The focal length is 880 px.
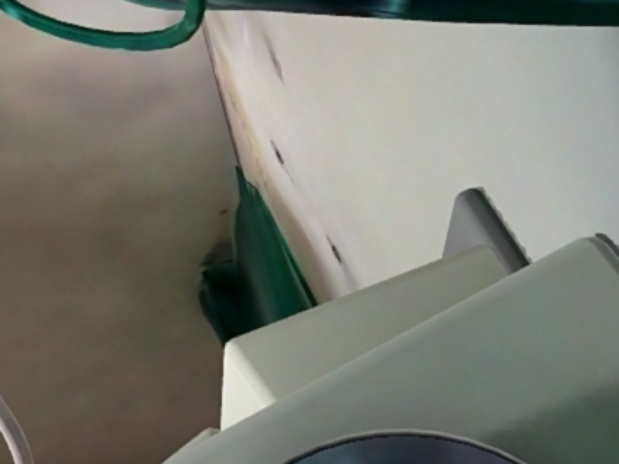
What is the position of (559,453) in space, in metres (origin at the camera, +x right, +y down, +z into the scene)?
(0.048, 0.042, 0.161)

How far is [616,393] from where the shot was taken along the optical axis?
0.165 metres

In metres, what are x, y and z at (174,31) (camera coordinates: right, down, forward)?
(-0.021, -0.031, 0.143)

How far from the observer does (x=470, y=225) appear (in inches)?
9.30

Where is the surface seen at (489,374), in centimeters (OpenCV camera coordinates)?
(3.6, 2.8, 17.1)

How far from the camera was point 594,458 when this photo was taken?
6.28 inches

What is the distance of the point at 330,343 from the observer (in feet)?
0.744

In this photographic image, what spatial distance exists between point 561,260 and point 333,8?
8.6cm

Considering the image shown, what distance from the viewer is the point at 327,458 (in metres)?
0.131

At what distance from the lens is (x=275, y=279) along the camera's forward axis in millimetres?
692

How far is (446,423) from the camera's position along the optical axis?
16.7 centimetres

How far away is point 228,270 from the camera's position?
2.849 ft

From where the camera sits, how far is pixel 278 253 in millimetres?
672
